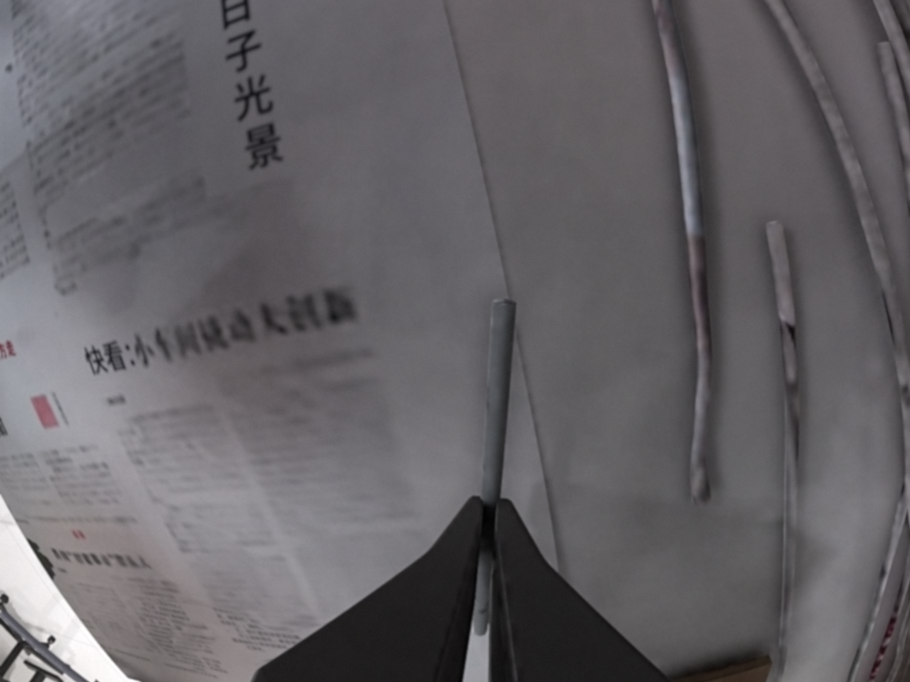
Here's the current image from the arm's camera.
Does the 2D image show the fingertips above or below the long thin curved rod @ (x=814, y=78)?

Below.

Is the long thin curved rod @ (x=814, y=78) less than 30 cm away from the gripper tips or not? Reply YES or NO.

YES.

